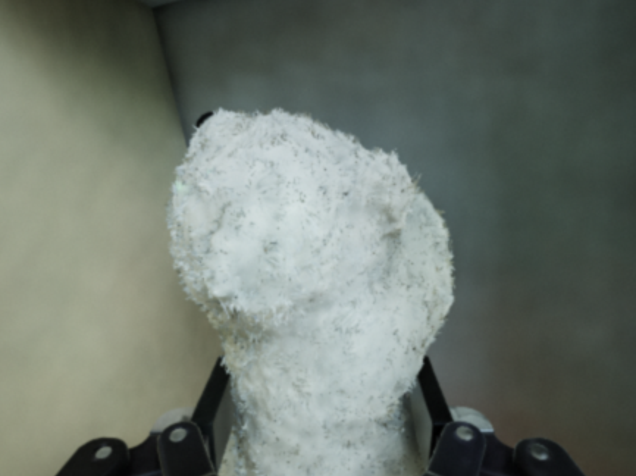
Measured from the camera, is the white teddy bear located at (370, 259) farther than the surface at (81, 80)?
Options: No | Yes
No
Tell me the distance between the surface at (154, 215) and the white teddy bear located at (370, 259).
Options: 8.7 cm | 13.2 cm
13.2 cm
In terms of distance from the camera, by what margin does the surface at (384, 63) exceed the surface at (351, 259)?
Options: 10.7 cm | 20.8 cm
10.7 cm
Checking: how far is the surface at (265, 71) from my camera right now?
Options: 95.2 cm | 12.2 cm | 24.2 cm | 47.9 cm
24.2 cm
